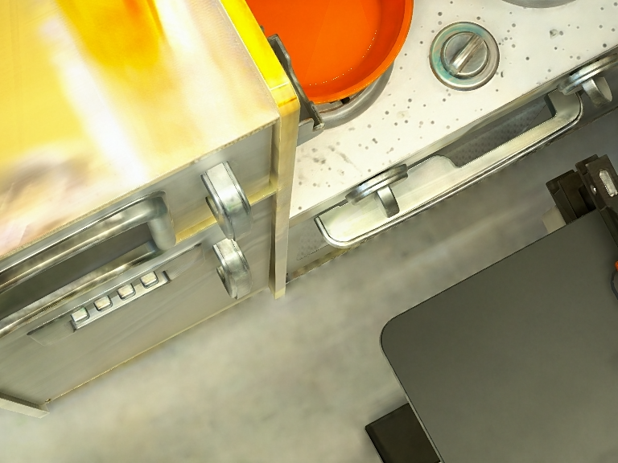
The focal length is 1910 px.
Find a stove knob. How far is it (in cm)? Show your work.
Position in the image: (460, 51)
Edge pixels: (447, 72), (481, 37)
Span in pixels = sqrt((481 - 447)^2 + (72 - 37)^2) = 49 px
Real span: about 3.7 cm
Depth = focal length * real span / span in pixels = 1910 * 3.7 / 49 = 144.2 cm
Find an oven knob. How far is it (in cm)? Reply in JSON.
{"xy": [601, 89], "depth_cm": 150.1}
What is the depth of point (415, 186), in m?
1.58
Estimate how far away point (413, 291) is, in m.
2.01
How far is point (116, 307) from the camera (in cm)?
145.5
